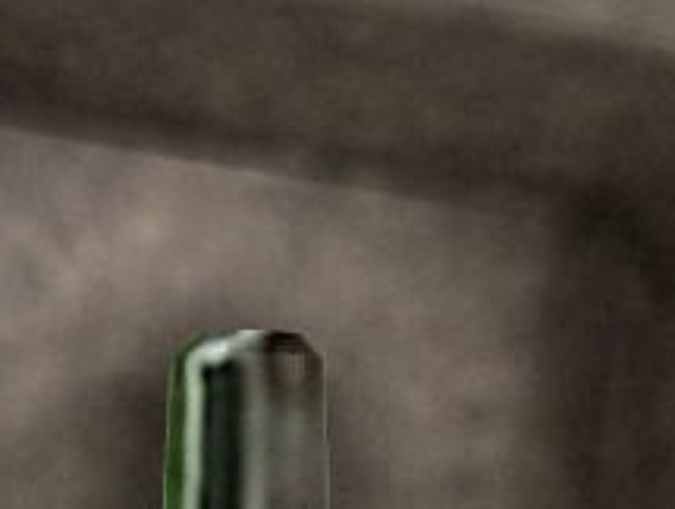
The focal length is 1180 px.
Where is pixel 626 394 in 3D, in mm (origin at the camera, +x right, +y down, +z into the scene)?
(38, 19, 161)

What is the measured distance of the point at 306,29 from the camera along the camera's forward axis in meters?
0.145

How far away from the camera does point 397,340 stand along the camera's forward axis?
0.532ft

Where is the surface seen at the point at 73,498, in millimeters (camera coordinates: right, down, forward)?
(-35, 33, 155)

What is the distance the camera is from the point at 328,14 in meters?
0.143

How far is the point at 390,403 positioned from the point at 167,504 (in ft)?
0.115

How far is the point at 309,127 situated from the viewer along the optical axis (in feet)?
0.526

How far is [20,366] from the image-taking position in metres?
0.158

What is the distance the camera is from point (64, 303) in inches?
6.29

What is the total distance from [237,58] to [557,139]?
0.043m

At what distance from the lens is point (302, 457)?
0.140 m

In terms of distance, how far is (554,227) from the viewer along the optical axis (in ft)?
0.545

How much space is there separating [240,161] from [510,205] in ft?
0.124

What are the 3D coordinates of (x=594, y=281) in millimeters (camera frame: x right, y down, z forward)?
(35, 4, 165)

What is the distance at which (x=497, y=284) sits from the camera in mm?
164
